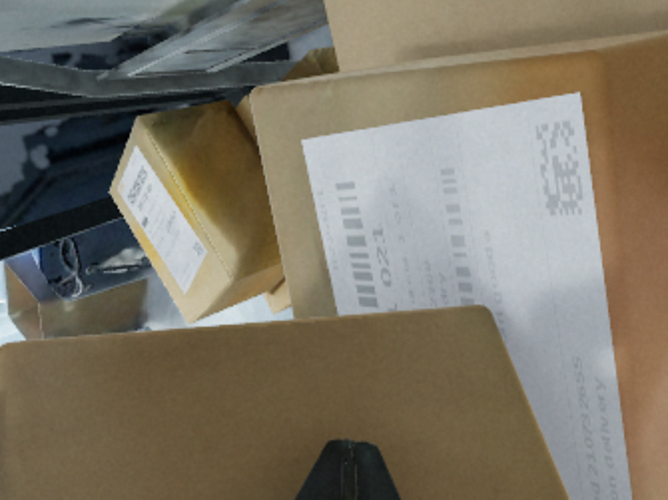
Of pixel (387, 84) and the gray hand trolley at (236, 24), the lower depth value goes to pixel (387, 84).
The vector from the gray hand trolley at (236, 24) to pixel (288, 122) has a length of 17.2 inches.
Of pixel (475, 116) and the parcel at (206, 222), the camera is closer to pixel (475, 116).
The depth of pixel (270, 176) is 7.0 inches.
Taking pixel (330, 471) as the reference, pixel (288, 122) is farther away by 3.3 inches.
